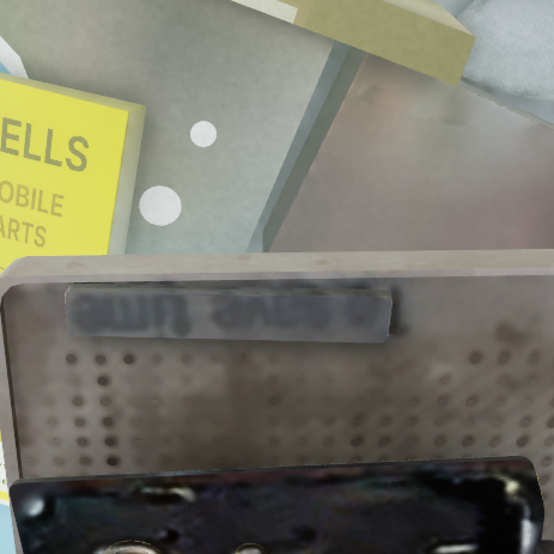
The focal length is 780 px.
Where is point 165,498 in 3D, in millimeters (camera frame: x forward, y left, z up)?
(96, 14, -28)

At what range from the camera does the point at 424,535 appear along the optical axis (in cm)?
10.0

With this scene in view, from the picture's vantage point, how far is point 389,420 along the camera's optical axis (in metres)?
0.13

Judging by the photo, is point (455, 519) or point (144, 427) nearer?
point (455, 519)

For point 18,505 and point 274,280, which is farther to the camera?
point 274,280

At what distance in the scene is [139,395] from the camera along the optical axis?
0.411 feet

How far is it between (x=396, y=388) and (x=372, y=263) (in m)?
0.02

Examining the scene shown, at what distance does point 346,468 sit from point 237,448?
1.48 inches

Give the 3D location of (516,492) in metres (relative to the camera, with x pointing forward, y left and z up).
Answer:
(0.098, -0.030, -0.027)

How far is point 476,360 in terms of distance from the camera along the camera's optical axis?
0.12m

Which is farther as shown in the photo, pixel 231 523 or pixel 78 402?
pixel 78 402

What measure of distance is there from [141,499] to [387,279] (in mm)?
48

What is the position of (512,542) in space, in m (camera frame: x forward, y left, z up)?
(0.101, -0.031, -0.035)

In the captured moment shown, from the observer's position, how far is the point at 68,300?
116mm

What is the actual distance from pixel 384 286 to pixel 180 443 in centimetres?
4.3

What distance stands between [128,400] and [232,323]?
0.077 ft

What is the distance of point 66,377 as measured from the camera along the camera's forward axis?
12.4 centimetres

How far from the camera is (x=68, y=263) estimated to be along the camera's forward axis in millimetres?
120

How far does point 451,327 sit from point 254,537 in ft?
0.15

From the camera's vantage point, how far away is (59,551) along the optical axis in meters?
0.10

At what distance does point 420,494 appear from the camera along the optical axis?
9.7 cm
